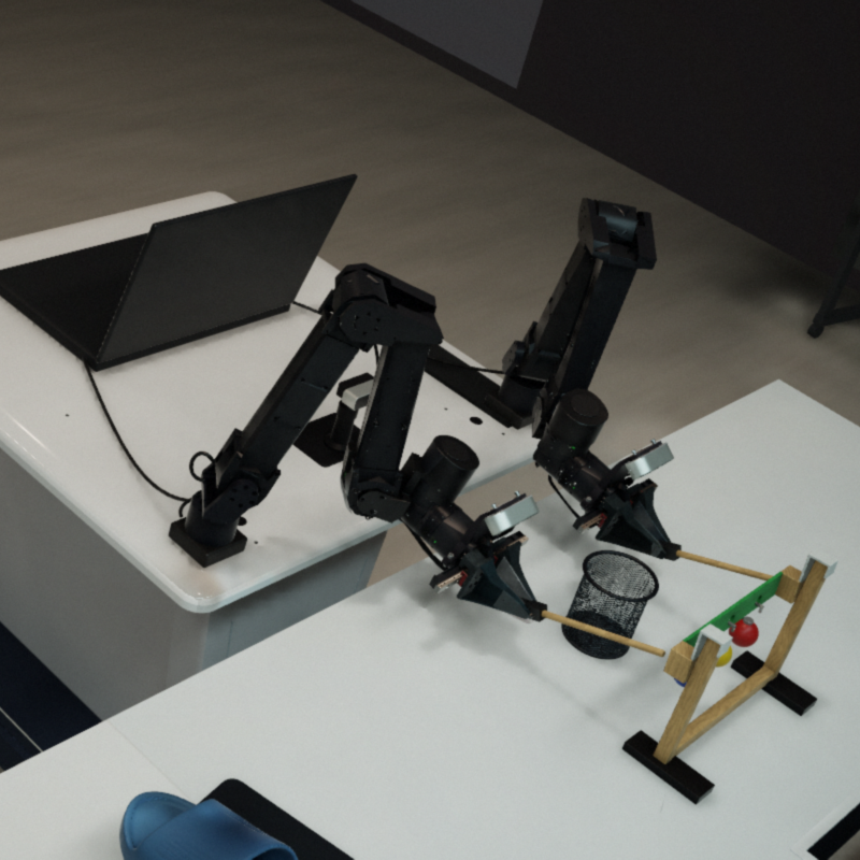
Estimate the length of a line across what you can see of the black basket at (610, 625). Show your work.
True size ≈ 8.1 cm
Edge pixels: (581, 580), (647, 602)
Size in pixels = √((647 - 581)² + (602 - 580)²) = 70 px
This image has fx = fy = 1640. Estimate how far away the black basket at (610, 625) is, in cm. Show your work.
Distance = focal length · true size / size in pixels = 1640 · 8.1 / 70 = 189.8 cm
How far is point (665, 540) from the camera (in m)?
2.020
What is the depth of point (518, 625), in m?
1.970
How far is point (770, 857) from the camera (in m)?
1.730
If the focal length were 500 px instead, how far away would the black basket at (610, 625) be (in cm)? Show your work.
Distance = focal length · true size / size in pixels = 500 · 8.1 / 70 = 57.9 cm
